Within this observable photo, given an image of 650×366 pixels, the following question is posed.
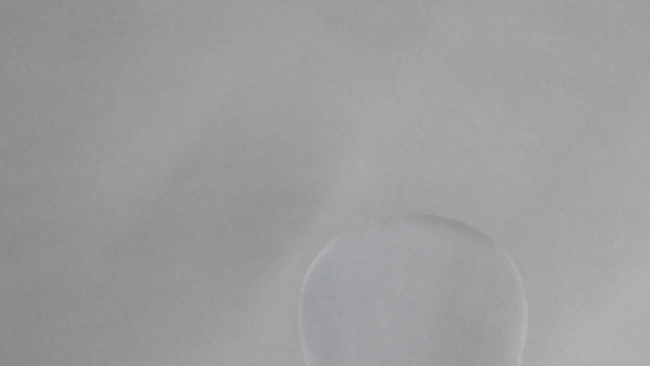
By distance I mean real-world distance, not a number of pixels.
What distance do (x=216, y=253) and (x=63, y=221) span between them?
1.28 inches

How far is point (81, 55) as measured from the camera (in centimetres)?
20.6

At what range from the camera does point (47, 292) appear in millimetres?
237

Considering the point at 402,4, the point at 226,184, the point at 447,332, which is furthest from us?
the point at 226,184

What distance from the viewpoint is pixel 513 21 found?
19.7 cm

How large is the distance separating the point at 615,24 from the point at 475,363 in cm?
10.1

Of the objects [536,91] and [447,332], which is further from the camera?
[536,91]

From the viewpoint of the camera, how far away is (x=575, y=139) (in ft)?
0.686

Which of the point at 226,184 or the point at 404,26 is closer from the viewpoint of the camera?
the point at 404,26

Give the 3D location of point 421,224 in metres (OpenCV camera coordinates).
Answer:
(0.012, 0.005, 0.132)

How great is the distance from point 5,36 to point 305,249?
0.238 feet

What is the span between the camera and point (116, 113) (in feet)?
0.697

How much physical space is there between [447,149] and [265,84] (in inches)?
1.50

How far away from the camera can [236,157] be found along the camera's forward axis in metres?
0.216

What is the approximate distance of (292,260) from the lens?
22.9 centimetres

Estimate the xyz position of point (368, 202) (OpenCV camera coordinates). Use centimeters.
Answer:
(0.9, 0.4, 22.0)

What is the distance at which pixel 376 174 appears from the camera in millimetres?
216

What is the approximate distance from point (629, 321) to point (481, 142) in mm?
58

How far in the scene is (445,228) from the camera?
132 mm

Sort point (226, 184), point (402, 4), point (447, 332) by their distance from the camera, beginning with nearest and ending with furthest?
point (447, 332) → point (402, 4) → point (226, 184)

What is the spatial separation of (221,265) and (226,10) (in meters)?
0.059

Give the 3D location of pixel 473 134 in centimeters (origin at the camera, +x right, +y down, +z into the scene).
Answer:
(2.9, -1.0, 21.0)
